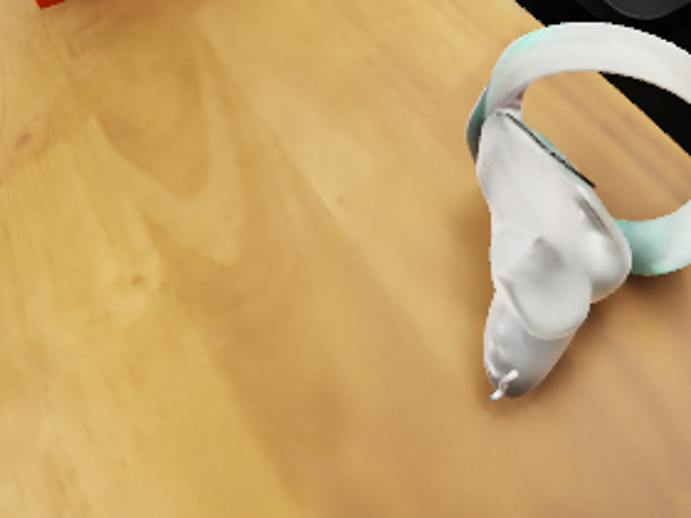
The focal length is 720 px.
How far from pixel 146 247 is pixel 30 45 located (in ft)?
0.692

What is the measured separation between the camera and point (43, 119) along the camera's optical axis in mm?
396

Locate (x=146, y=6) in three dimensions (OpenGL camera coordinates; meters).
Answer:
(-0.128, 0.157, -0.424)

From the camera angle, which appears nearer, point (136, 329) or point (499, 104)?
point (499, 104)

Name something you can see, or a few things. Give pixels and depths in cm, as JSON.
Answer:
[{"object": "hand controller", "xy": [591, 257], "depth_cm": 23.0}]

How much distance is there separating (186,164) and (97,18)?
160mm

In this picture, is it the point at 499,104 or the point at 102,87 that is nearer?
the point at 499,104

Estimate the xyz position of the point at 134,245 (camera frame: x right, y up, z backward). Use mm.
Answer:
(-100, 7, -332)

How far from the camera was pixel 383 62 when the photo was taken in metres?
0.351

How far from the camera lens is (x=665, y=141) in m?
0.293

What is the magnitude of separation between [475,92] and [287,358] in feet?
0.495

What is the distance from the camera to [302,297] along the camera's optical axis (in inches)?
11.68

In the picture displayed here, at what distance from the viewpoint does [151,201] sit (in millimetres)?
342

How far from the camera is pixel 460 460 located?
0.249 meters

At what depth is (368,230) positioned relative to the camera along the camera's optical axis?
1.000 ft

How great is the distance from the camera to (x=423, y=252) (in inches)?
11.56

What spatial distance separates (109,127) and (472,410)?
0.813 ft
